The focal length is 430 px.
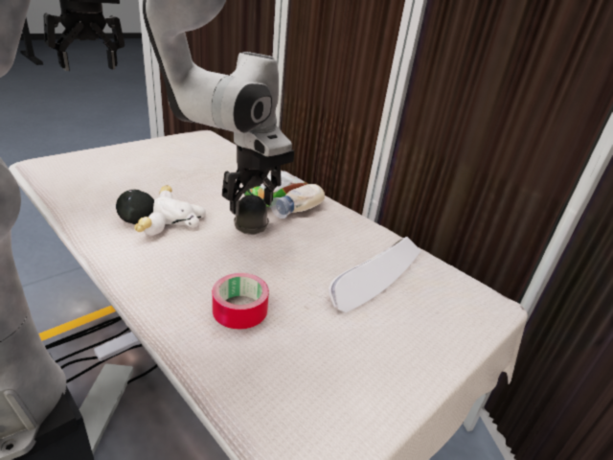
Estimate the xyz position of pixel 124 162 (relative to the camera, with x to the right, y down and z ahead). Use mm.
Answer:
(-533, -197, 1253)

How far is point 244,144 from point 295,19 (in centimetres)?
78.6

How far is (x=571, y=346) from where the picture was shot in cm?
103.2

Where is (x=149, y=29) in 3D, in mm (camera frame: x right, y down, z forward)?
(-240, -307, 657)

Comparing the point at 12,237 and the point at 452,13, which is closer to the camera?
the point at 452,13

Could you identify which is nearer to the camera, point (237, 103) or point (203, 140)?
point (237, 103)

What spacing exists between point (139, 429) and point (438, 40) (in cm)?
140.1

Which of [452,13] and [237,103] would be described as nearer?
[237,103]

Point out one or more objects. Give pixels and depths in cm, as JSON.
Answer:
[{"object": "cream bottle", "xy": [306, 194], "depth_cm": 108.8}, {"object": "red tape roll", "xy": [251, 312], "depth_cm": 72.5}, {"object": "white flat panel", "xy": [394, 263], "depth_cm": 92.2}, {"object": "black cup", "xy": [256, 214], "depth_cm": 96.8}]

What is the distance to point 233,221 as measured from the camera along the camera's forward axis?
103.4cm

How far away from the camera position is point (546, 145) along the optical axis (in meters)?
1.006

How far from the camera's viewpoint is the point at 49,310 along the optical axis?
5.587ft

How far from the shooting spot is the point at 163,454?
4.142 ft

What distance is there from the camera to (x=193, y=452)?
50.27 inches

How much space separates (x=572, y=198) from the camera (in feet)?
3.281

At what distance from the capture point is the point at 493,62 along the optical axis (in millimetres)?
1016

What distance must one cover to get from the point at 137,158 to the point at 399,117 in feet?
2.560

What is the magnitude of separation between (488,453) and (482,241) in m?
0.710
